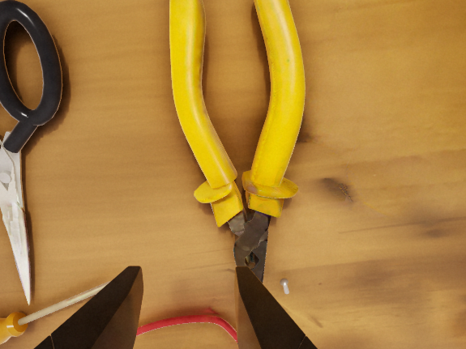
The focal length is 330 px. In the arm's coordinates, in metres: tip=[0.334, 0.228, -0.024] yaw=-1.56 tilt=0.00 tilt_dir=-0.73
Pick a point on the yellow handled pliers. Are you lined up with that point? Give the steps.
Yellow handled pliers: at (278, 137)
Where the gripper would land: (196, 198)
Offset right in the picture ≈ 0.036 m
Offset up in the picture ≈ 0.033 m
Picture right, in the arm's axes = (cos(yaw), sin(yaw)) = (cos(-1.56), sin(-1.56)) = (0.011, -1.000)
Picture up, in the arm's axes = (-sin(yaw), cos(yaw)) = (1.000, 0.011)
Move = offset right · picture right + offset up · picture up = 0.036 · (0.011, -1.000) + 0.033 · (1.000, 0.011) = (0.033, -0.036) m
Target = tip + move = (0.334, 0.228) + (0.033, -0.036) = (0.367, 0.192) m
Distance to move = √(0.033² + (-0.036)²) = 0.049 m
Lined up (within 0.02 m)? 0.049 ≥ 0.02, so no
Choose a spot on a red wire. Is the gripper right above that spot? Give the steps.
Red wire: at (178, 319)
Where the gripper would land: (196, 198)
Offset right in the picture ≈ -0.013 m
Offset up in the picture ≈ -0.090 m
Picture right, in the arm's axes = (cos(yaw), sin(yaw)) = (cos(-1.56), sin(-1.56)) = (0.011, -1.000)
Picture up, in the arm's axes = (-sin(yaw), cos(yaw)) = (1.000, 0.011)
Move = offset right · picture right + offset up · picture up = -0.013 · (0.011, -1.000) + (-0.090) · (1.000, 0.011) = (-0.090, 0.012) m
Target = tip + move = (0.334, 0.228) + (-0.090, 0.012) = (0.244, 0.240) m
Distance to move = √((-0.090)² + 0.012²) = 0.091 m
Lined up (within 0.02 m)? 0.091 ≥ 0.02, so no
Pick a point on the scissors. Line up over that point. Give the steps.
Scissors: at (10, 9)
Where the gripper would land: (196, 198)
Offset right in the picture ≈ -0.073 m
Offset up in the picture ≈ 0.083 m
Picture right, in the arm's axes = (cos(yaw), sin(yaw)) = (cos(-1.56), sin(-1.56)) = (0.011, -1.000)
Picture up, in the arm's axes = (-sin(yaw), cos(yaw)) = (1.000, 0.011)
Move = offset right · picture right + offset up · picture up = -0.073 · (0.011, -1.000) + 0.083 · (1.000, 0.011) = (0.082, 0.074) m
Target = tip + move = (0.334, 0.228) + (0.082, 0.074) = (0.416, 0.302) m
Distance to move = √(0.082² + 0.074²) = 0.110 m
Lined up to begin with (within 0.02 m)? 0.110 ≥ 0.02, so no
